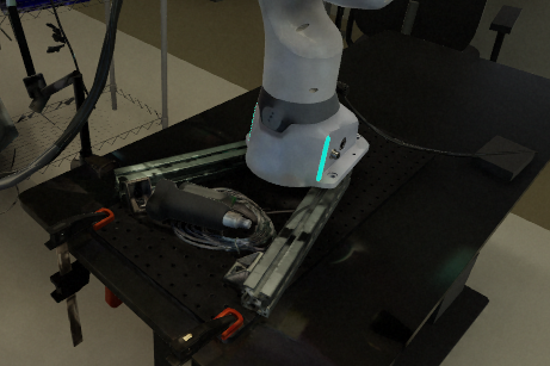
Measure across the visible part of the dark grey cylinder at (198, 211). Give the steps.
True size ≈ 6.0 cm
Edge pixels: (196, 225), (202, 186)
Size in pixels = sqrt((202 - 196)^2 + (225 - 186)^2) = 39 px
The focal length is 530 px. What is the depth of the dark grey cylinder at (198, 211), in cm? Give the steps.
Distance = focal length * true size / size in pixels = 530 * 6.0 / 39 = 81.5 cm
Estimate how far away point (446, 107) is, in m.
1.200
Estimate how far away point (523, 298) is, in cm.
174.0
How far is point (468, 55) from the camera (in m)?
1.470
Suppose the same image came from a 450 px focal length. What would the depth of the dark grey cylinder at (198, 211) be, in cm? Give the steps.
Distance = focal length * true size / size in pixels = 450 * 6.0 / 39 = 69.2 cm
